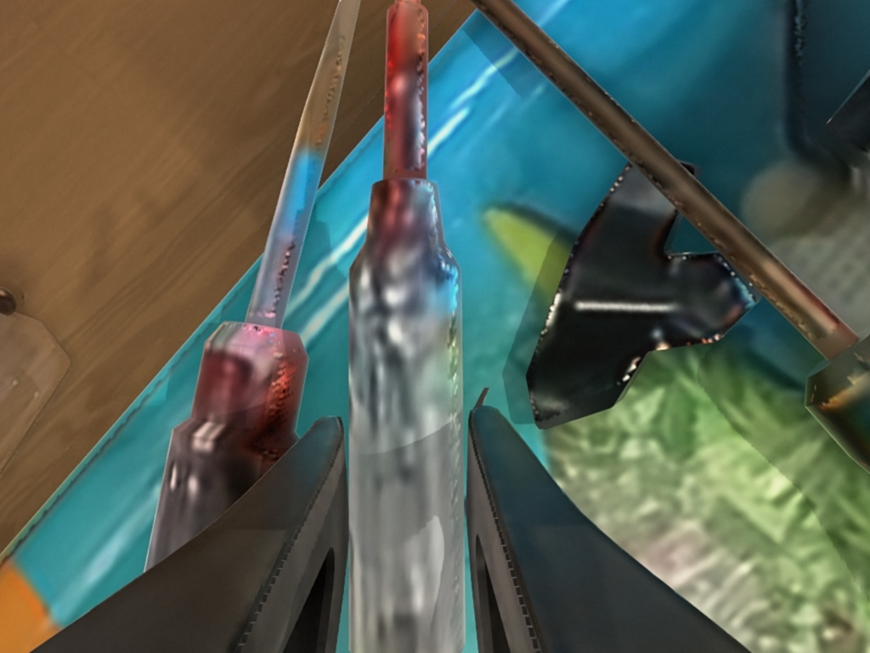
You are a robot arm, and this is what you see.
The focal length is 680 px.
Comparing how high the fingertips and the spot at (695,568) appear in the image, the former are higher.
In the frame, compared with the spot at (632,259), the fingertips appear lower.
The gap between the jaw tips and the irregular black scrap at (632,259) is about 54 millimetres.
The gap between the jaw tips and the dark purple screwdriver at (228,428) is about 33 millimetres.
